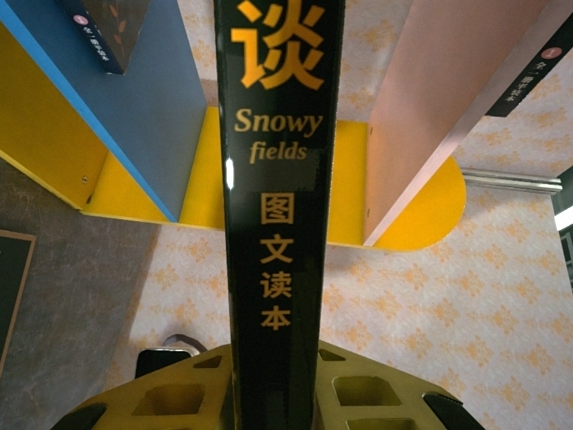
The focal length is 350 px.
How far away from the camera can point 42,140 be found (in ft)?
1.258

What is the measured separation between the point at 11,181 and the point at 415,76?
16.51 inches

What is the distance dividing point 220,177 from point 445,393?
468 mm

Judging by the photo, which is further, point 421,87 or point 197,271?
point 197,271

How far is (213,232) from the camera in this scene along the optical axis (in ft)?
2.688

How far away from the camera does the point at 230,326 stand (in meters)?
0.050

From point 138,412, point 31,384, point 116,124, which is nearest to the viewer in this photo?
point 138,412

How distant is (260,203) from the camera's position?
4.3cm

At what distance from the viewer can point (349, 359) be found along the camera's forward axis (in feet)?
0.253

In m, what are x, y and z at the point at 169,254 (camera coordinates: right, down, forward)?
(-0.268, 0.092, 0.794)

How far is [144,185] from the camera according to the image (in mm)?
371

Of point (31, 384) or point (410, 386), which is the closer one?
point (410, 386)

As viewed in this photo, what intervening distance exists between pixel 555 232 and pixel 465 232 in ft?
0.700

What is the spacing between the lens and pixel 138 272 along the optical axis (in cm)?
70.1

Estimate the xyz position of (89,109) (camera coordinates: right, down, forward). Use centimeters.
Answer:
(-14.4, -7.7, 25.2)

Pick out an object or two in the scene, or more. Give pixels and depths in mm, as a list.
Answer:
- black book (274, 297): 49 mm

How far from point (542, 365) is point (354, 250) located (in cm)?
43.6

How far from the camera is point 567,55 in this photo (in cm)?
57.5
